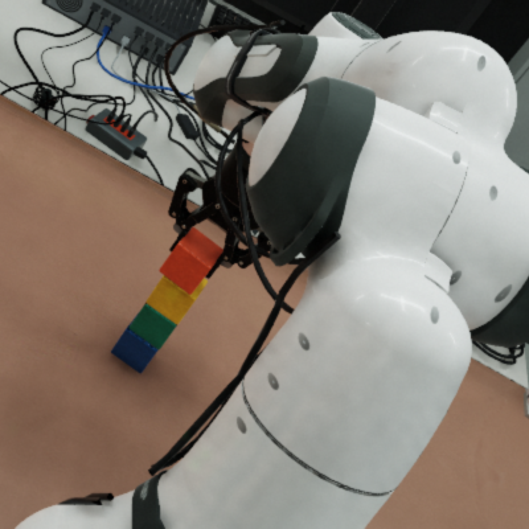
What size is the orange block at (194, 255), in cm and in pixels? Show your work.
Actual size ≈ 6.9 cm
Endpoints: (174, 282), (208, 238)
Size in the image = sqrt((208 - 174)^2 + (282 - 238)^2) = 56 px
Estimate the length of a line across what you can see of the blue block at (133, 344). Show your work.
Actual size ≈ 5.1 cm
Endpoints: (121, 335), (153, 358)
Size in the image = sqrt((153 - 121)^2 + (358 - 335)^2) = 39 px
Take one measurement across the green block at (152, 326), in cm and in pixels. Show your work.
Actual size ≈ 4.8 cm
Endpoints: (137, 316), (167, 337)
Size in the image = sqrt((167 - 137)^2 + (337 - 316)^2) = 37 px
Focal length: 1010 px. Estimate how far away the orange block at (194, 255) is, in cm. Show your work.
Depth = focal length * actual size / size in the image = 1010 * 6.9 / 56 = 124.4 cm
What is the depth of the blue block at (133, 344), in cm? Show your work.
Depth = focal length * actual size / size in the image = 1010 * 5.1 / 39 = 132.1 cm
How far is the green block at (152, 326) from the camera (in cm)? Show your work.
Depth = focal length * actual size / size in the image = 1010 * 4.8 / 37 = 131.0 cm
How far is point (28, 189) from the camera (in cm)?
151.4
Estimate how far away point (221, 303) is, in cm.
153.1
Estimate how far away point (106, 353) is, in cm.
134.8
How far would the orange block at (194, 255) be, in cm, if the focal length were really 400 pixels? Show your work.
Depth = focal length * actual size / size in the image = 400 * 6.9 / 56 = 49.3 cm
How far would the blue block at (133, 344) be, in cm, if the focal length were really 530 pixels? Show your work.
Depth = focal length * actual size / size in the image = 530 * 5.1 / 39 = 69.3 cm
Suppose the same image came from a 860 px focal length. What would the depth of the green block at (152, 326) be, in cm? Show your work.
Depth = focal length * actual size / size in the image = 860 * 4.8 / 37 = 111.6 cm
